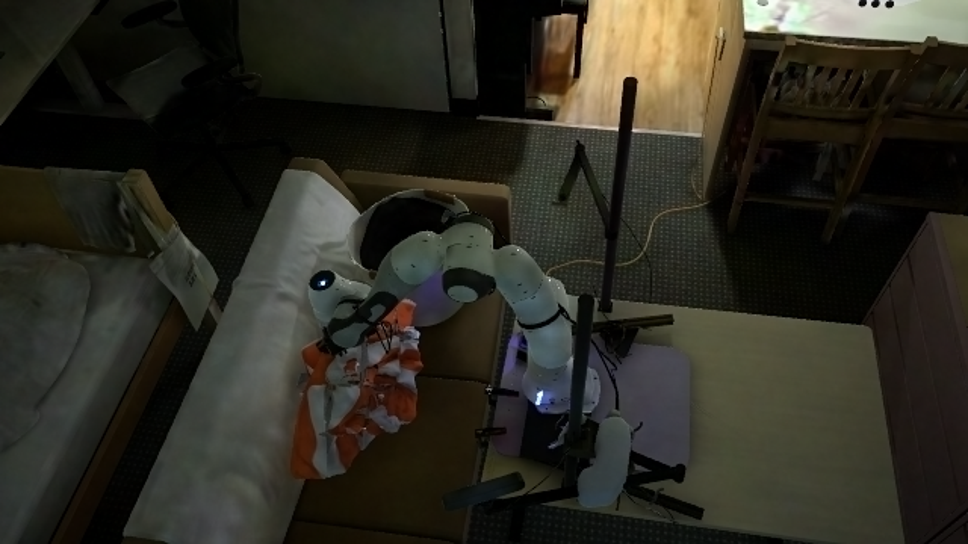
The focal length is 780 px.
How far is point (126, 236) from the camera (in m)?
2.73
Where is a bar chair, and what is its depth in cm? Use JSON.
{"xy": [778, 102], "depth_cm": 302.0}
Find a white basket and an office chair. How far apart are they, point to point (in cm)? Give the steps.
White basket: at (451, 204), depth ≈ 272.1 cm
Office chair: at (156, 91), depth ≈ 352.7 cm
Difference in the image plane ≈ 149.0 cm
Depth difference = 352.7 - 272.1 = 80.6 cm
Total distance = √(difference in the image plane² + depth difference²) = √(149.0² + 80.6²) = 169.4 cm
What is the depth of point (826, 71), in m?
2.81
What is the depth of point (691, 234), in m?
3.57
